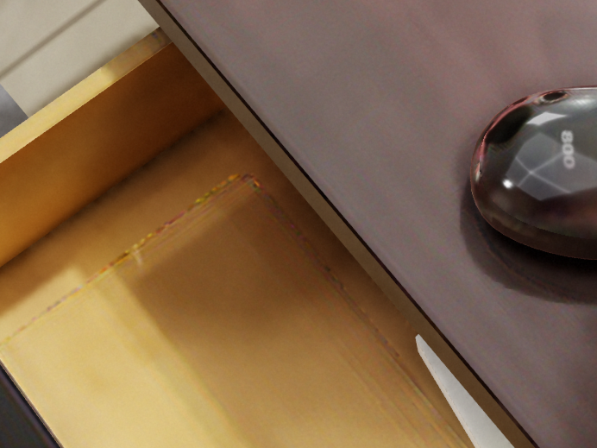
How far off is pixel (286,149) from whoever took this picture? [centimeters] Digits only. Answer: 67.9
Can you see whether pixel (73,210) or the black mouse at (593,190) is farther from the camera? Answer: pixel (73,210)
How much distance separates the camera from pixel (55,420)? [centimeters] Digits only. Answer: 75.7
